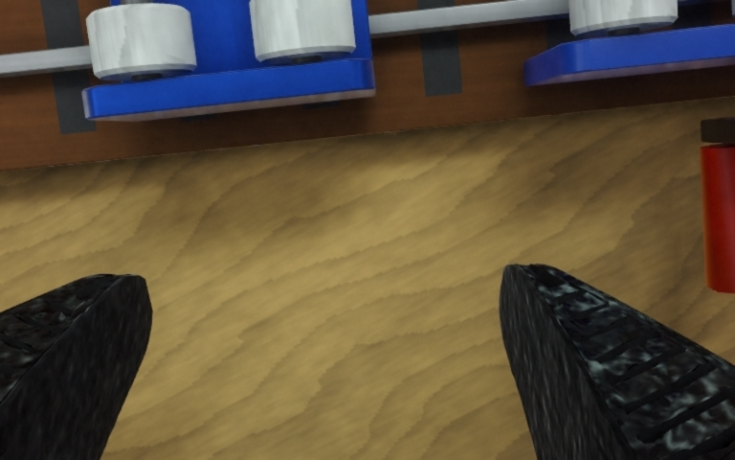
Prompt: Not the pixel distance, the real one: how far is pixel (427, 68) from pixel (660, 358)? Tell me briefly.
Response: 6.6cm or so.

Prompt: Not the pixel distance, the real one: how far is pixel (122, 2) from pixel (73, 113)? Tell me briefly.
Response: 3.3cm or so.

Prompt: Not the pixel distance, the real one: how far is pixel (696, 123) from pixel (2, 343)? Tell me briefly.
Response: 11.4cm or so.

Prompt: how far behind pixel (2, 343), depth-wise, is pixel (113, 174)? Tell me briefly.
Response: Pixel (113, 174) is 6.1cm farther back.

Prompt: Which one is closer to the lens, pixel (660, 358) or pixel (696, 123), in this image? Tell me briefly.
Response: Pixel (660, 358) is nearer.

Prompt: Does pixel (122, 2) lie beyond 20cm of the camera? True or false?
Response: false

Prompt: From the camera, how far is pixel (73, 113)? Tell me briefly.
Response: I'd say 12.4cm.

